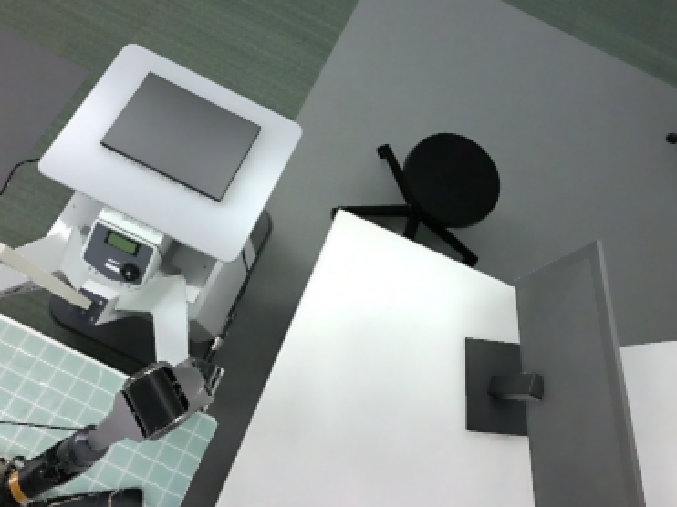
**please estimate depth for the monitor at column 573, row 422
Give it in m. A rough figure will do.**
Roughly 1.1 m.

**Depth of the laptop at column 196, row 134 from the viewer? Give it in m. A rough figure will do.**
1.3 m.

**Point column 334, row 155 or point column 208, row 374: which one is nearer the camera?**
Point column 208, row 374 is closer to the camera.

**Checking: how far is point column 11, row 181 from my camera right now? Give it in m. A rough figure will do.**
1.9 m.

**What is the Euclidean distance between the laptop at column 196, row 134 and point column 597, row 360? Give it in m. A rough figure will do.**
Best guess: 1.0 m.

